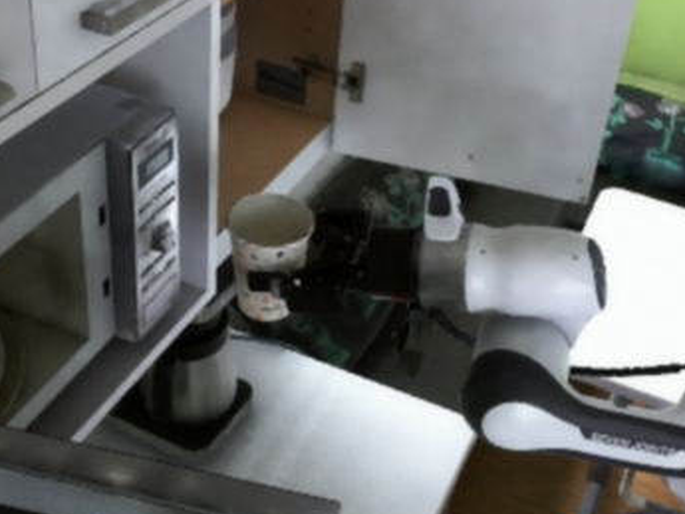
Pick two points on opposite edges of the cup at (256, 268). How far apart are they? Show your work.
True size ≈ 12.7 cm
Edges: (245, 313), (276, 194)
Size in pixels = √((276 - 245)² + (313 - 194)²) = 123 px
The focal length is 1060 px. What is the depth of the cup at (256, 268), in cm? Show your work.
Distance from the camera = focal length · true size / size in pixels = 1060 · 12.7 / 123 = 109.4 cm
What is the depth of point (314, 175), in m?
2.632
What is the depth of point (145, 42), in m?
0.985
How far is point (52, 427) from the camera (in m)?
1.082
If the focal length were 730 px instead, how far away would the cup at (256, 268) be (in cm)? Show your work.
Distance from the camera = focal length · true size / size in pixels = 730 · 12.7 / 123 = 75.4 cm
